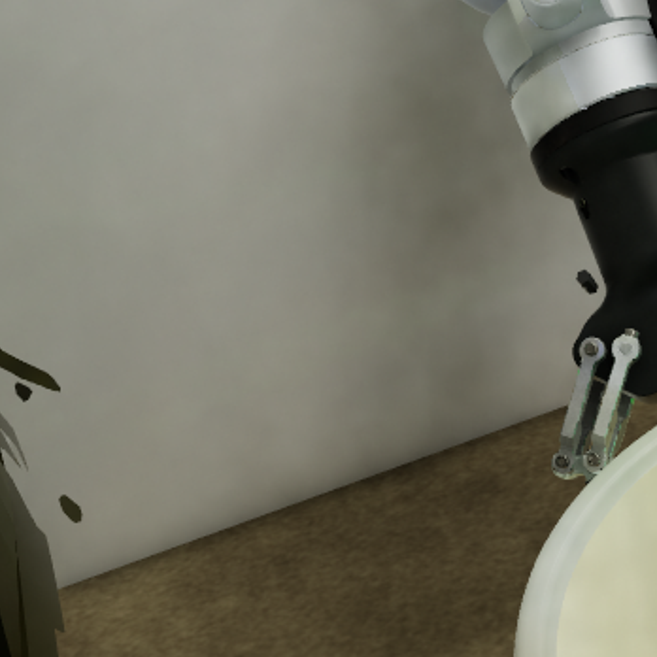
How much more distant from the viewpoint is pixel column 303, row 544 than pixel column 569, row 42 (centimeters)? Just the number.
29

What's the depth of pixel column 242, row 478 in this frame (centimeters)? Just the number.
102

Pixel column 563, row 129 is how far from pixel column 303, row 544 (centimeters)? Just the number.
36

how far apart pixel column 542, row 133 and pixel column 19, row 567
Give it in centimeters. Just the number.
28

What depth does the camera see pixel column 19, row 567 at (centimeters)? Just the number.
59

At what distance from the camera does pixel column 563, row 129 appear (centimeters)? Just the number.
72

